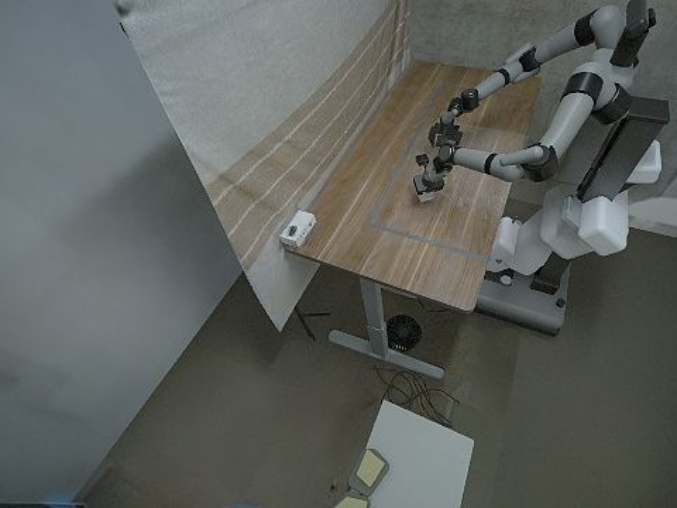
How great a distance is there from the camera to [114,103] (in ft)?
4.646

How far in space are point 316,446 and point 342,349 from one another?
19.46 inches

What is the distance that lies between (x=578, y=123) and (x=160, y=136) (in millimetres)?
1598

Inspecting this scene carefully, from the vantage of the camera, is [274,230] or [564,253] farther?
[564,253]

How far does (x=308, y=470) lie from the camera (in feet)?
5.465

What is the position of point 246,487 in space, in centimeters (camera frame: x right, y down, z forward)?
(-41.7, 108.1, 167.3)

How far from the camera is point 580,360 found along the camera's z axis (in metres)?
1.728

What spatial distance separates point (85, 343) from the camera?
159.8 cm

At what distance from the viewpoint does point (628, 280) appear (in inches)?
76.18

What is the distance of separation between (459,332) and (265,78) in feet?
5.188

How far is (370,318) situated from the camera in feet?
5.061

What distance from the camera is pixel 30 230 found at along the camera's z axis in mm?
1304

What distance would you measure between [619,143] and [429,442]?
1.316 metres

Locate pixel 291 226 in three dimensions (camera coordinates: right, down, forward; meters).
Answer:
(-0.169, -0.103, 1.340)

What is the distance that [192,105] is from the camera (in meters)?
0.836

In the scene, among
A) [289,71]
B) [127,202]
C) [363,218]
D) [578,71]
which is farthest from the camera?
[127,202]

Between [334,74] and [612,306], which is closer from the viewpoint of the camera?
[334,74]
